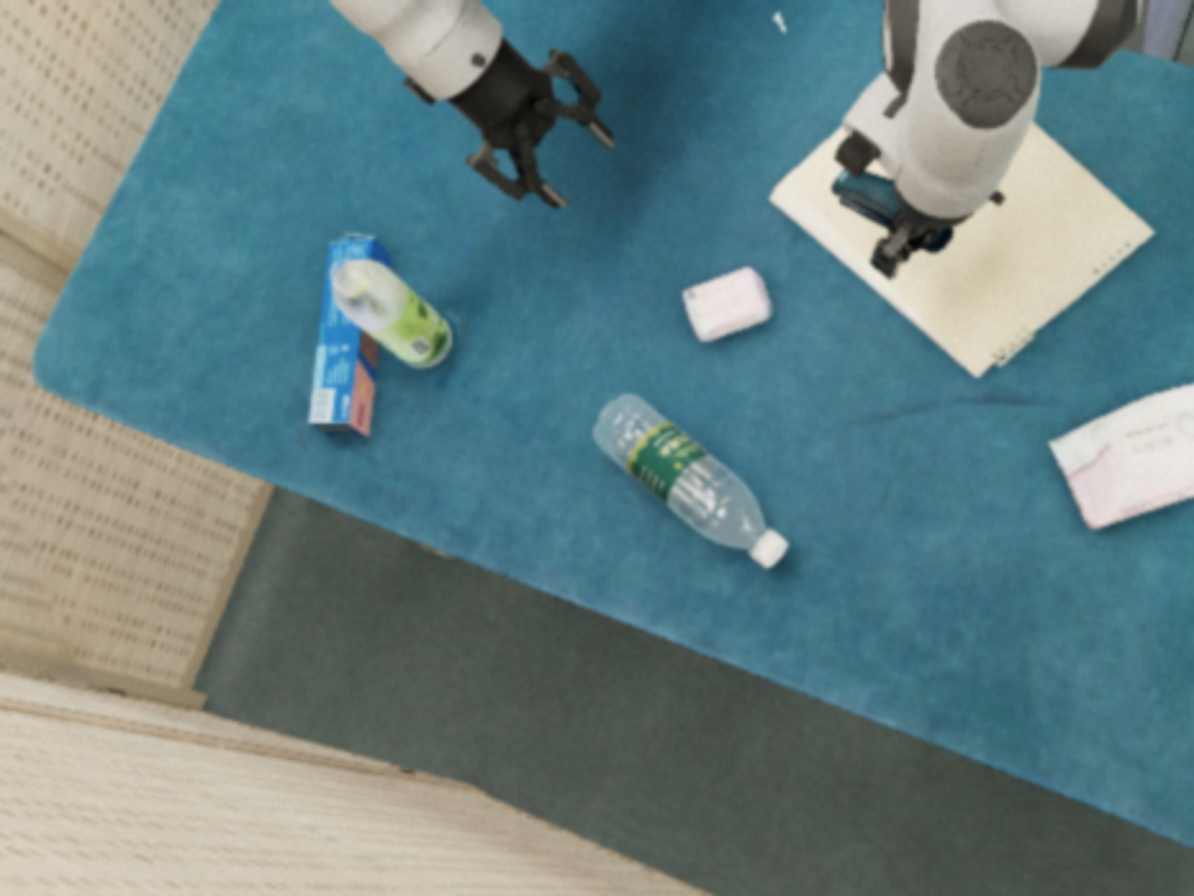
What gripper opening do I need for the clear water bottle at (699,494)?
6 cm
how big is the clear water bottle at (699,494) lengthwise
20 cm
